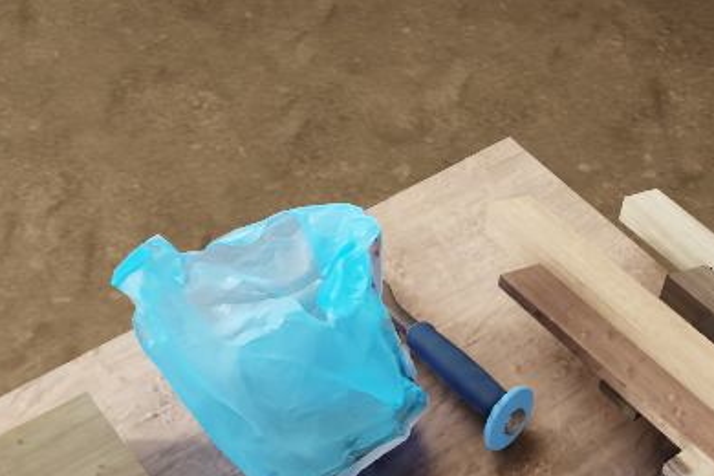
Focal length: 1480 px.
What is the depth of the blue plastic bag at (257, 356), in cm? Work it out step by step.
Physical size ≈ 16.6 cm
Edges: (168, 382), (391, 319)
Size in the image = √((391 − 168)² + (382 − 319)²) = 232 px
Distance = focal length × physical size ÷ size in the image = 1480 × 16.6 ÷ 232 = 105.9 cm
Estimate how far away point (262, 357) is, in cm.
104.3
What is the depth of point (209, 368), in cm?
103.5
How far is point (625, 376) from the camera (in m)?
1.156
